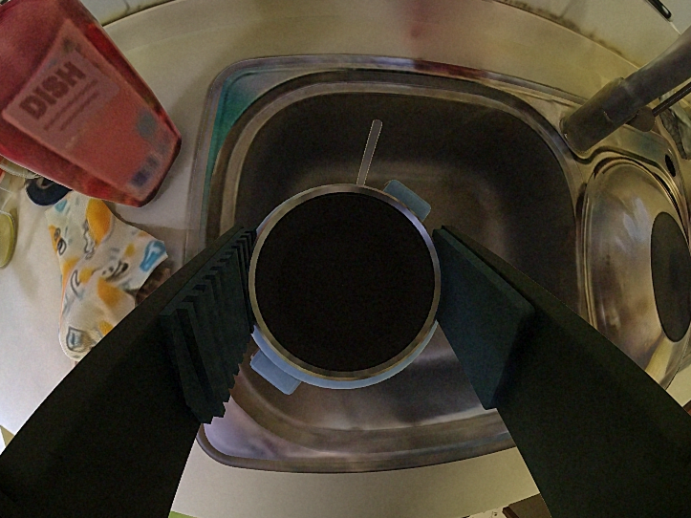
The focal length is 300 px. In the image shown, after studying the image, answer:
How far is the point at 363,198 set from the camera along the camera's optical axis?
0.08 meters

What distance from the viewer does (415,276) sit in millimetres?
89

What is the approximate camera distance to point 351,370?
0.229 feet

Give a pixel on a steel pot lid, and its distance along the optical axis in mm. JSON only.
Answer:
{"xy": [620, 306], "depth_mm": 202}

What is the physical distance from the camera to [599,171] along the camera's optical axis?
0.25 m

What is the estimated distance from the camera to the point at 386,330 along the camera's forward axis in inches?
3.87

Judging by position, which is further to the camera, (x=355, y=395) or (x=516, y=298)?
(x=355, y=395)

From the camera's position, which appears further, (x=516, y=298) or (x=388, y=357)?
(x=388, y=357)

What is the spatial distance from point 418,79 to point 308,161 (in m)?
0.17

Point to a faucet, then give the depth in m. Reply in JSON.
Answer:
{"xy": [596, 111], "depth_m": 0.200}

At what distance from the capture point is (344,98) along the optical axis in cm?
26.7

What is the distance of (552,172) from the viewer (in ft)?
0.89

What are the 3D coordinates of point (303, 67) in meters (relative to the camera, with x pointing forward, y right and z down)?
(0.250, -0.042, -0.187)

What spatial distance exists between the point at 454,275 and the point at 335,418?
0.22m

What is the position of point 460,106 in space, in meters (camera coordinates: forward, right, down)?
(0.268, 0.119, -0.158)

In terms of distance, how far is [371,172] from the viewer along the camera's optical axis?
0.39 metres

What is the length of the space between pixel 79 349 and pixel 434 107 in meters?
0.41

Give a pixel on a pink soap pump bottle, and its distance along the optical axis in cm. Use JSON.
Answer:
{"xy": [72, 115], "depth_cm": 11.5}

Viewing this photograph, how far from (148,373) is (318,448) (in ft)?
0.73

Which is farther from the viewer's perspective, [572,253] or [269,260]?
[572,253]
